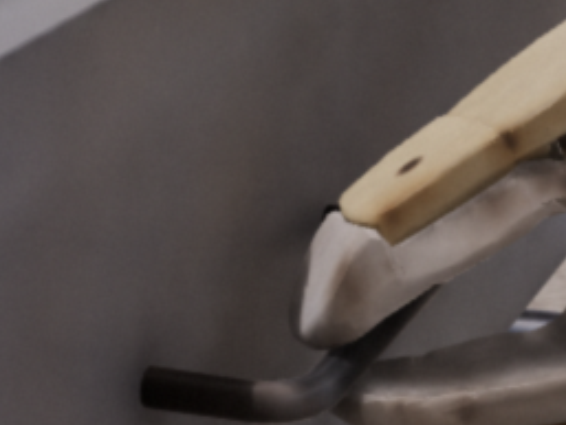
depth from camera for the spot at x=516, y=45
[A] 1060 mm
[B] 1848 mm
[C] 607 mm
C
How do the spot at x=67, y=1 and the spot at x=404, y=340 compare, which is closer to the camera?
[A] the spot at x=404, y=340
[B] the spot at x=67, y=1
B
Depth-wise, which is further back, the spot at x=355, y=166 or the spot at x=137, y=232?
[A] the spot at x=355, y=166
[B] the spot at x=137, y=232
A
What's the depth of the spot at x=234, y=364 in this frame?
[A] 1352 mm
[B] 650 mm
[C] 937 mm
[D] 450 mm
D
distance camera the spot at x=551, y=252
[A] 663 mm
[B] 1201 mm
[C] 2175 mm
A
If you measured straight from the spot at x=551, y=252 to the spot at x=67, y=1 with a ruler, what would you get?
[A] 305 mm
[B] 630 mm
A
